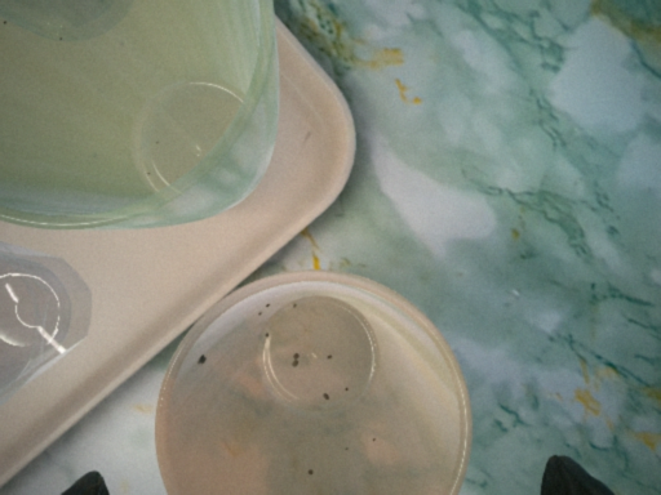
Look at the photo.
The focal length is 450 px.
the depth at the point at (557,101)?
Approx. 18.7cm.
Estimate the distance between the camera and the point at (504,205).
Approx. 18.6cm.
Guess how far the point at (132,405) is from the lens.
Approx. 18.2cm.
Could you tell me how far apart the point at (375,76) and the point at (504,205) really are?
Approx. 7.5cm.
Could you work out the distance between the point at (132,405) and the point at (557,101)?
Approx. 21.3cm.
How much distance separates the camera from the point at (579,137)?
Approx. 18.7cm.
I want to know how far the point at (488,240) is from the camera.
Approx. 18.5cm.
